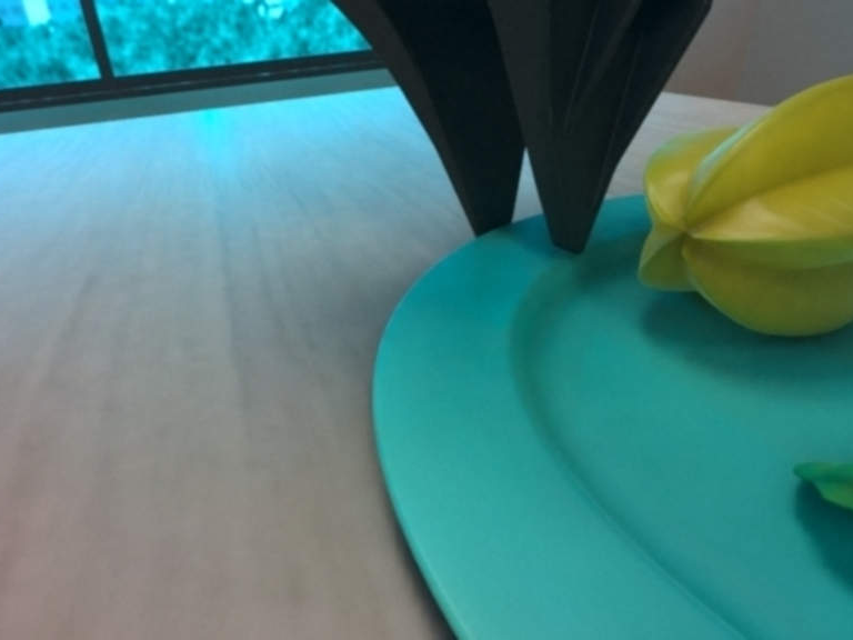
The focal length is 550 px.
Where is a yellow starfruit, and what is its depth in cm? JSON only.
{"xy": [831, 199], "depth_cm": 10.9}
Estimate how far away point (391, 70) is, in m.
0.180
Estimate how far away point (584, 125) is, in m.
0.159
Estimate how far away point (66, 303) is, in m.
0.205
